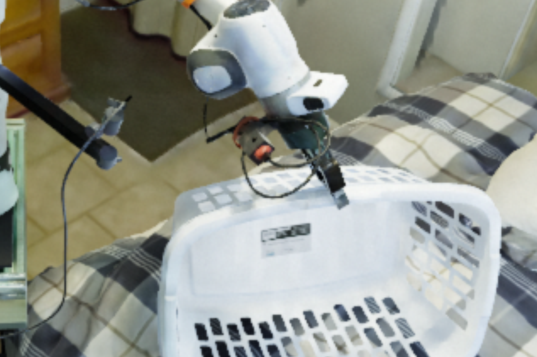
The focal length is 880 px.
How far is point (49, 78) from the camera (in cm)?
316.5
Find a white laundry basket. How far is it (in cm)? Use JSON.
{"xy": [261, 269], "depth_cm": 172.0}
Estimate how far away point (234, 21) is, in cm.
124.7
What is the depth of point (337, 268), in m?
1.755
